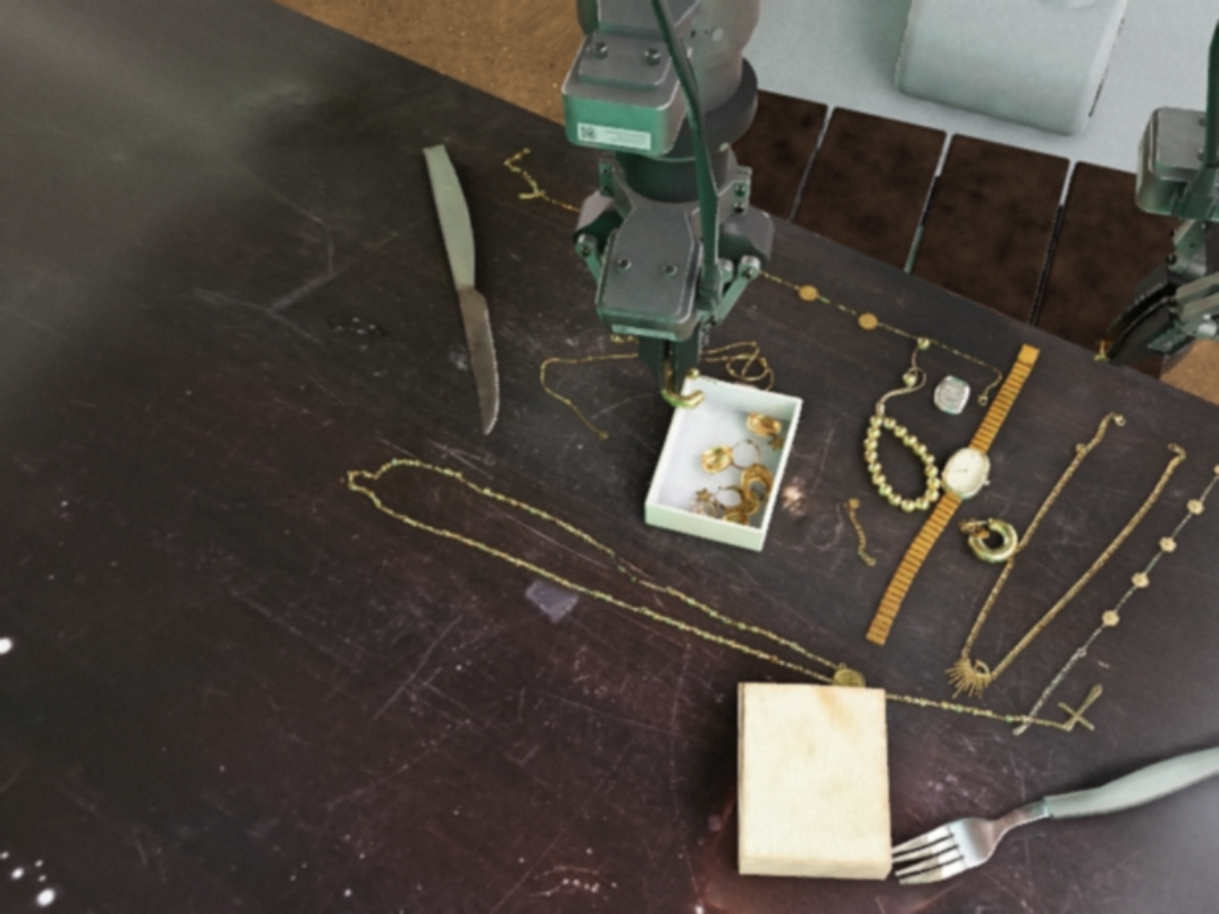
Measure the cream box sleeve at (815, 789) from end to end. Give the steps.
True span ≈ 8.9 cm
Opposite edges: (815, 685), (815, 877)
Span in the image = 877 - 685 = 192 px
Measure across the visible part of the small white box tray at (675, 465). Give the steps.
True span ≈ 9.0 cm
Opposite edges: (700, 536), (744, 382)
Span in the image = √((744 - 700)² + (536 - 382)²) = 160 px
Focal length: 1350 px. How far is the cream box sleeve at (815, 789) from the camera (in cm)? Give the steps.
Depth = focal length · true span / span in the image = 1350 · 8.9 / 192 = 62.6 cm
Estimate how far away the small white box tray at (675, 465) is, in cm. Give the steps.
Depth = focal length · true span / span in the image = 1350 · 9.0 / 160 = 75.9 cm
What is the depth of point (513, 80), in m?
1.801
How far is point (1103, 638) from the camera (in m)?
0.689
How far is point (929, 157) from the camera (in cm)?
115.5
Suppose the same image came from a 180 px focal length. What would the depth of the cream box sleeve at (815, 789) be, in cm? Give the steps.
Depth = focal length · true span / span in the image = 180 · 8.9 / 192 = 8.3 cm
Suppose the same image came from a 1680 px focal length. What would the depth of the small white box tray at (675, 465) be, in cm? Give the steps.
Depth = focal length · true span / span in the image = 1680 · 9.0 / 160 = 94.5 cm
